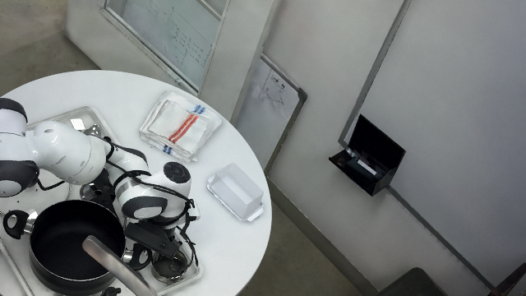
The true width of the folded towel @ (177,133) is 0.17m.
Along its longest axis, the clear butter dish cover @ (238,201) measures 0.16m.
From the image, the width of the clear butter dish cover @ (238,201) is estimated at 0.10m.
